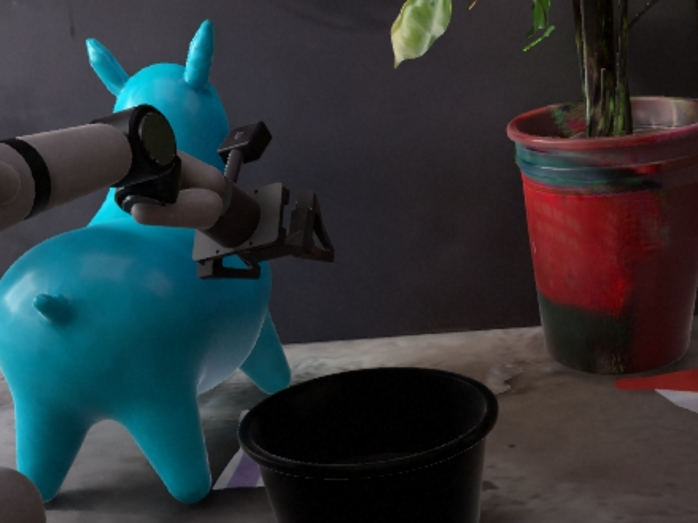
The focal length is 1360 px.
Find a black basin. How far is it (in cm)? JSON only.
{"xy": [382, 463], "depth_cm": 118.8}
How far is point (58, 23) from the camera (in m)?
1.915
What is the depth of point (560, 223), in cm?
166.3
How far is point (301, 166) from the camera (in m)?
1.921
